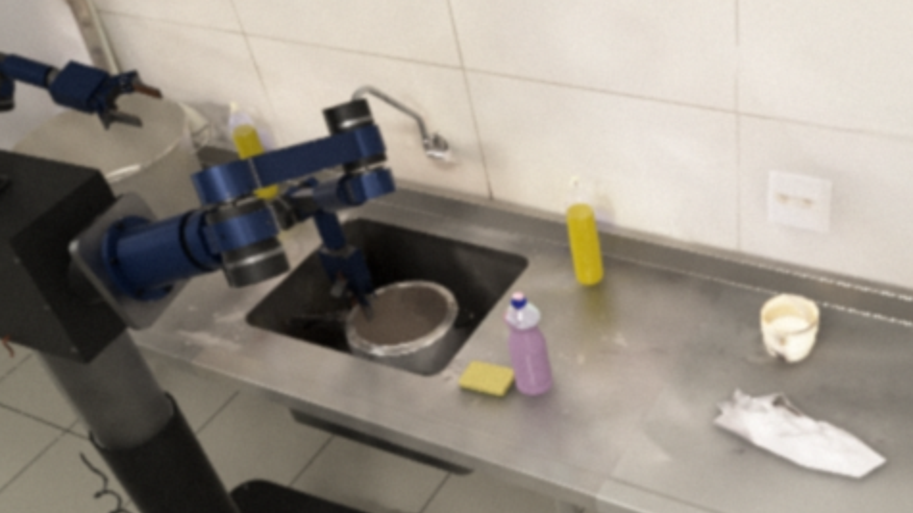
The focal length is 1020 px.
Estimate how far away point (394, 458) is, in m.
3.055
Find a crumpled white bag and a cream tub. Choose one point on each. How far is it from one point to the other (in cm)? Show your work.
Crumpled white bag: pixel (823, 439), depth: about 170.2 cm
Cream tub: pixel (794, 319), depth: about 193.5 cm
Gap in the image plane: about 20.9 cm
Depth gap = 193.5 - 170.2 = 23.3 cm
Total distance = sqrt(gap in the image plane^2 + depth gap^2) = sqrt(20.9^2 + 23.3^2) = 31.3 cm
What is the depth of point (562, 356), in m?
1.977
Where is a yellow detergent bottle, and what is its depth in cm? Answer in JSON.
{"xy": [573, 208], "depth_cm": 199.0}
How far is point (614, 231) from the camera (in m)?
2.149
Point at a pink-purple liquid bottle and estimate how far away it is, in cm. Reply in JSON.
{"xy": [529, 344], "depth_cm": 182.1}
